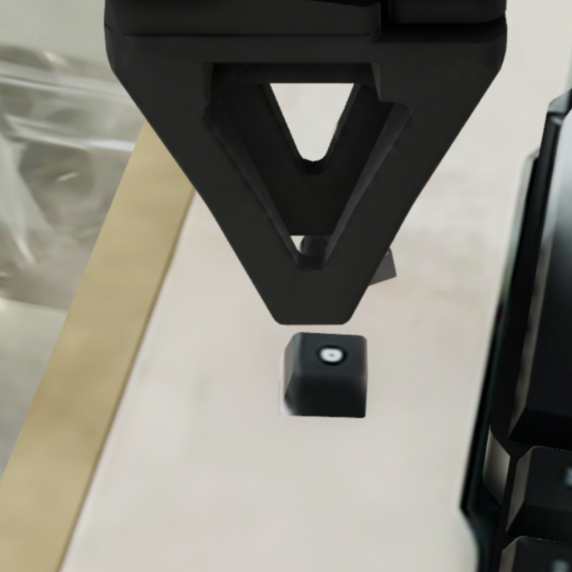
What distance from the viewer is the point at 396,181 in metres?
0.39

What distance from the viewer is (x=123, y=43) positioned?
35.8cm

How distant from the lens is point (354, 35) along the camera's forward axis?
0.36m

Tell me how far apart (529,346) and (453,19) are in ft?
0.33

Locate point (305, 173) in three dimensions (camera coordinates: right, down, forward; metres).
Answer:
(0.004, -0.023, 0.433)

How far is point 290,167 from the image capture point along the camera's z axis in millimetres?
432

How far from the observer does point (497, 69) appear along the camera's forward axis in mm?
361

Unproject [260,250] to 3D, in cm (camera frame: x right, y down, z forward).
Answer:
(-0.5, -0.7, 40.0)

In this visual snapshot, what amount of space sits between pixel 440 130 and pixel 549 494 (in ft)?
0.25

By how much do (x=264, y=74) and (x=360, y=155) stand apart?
62mm

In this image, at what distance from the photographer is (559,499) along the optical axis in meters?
0.40

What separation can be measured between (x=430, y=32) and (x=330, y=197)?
8.2cm

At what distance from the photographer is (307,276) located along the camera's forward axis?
40.5cm

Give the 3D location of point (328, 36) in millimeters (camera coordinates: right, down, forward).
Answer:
(7, -41, 356)

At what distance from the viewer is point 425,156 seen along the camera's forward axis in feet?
1.25

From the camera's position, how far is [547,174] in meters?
0.48
